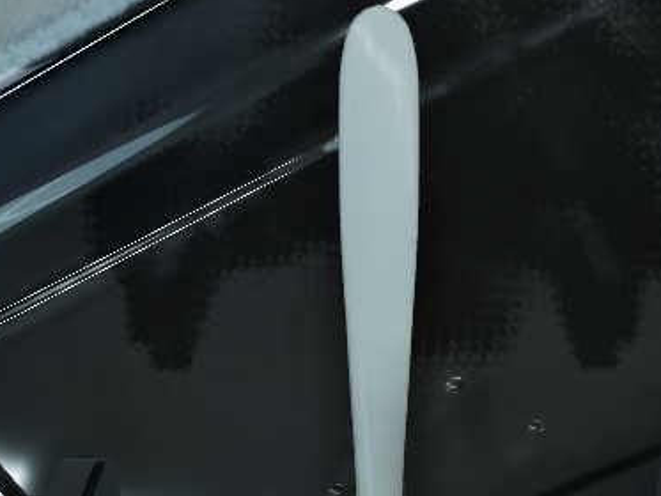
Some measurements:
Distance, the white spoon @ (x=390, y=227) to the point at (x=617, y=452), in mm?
They're about 64 mm apart.
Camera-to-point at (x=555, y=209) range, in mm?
The camera is 152 mm from the point at (x=555, y=209).
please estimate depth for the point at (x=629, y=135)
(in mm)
It's roughly 145 mm from the lens.
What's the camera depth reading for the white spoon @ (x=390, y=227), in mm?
The camera is 146 mm from the white spoon @ (x=390, y=227).
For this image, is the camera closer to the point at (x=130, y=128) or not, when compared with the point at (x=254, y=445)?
Yep
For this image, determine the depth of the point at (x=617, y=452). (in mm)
Roughly 172 mm from the viewpoint.
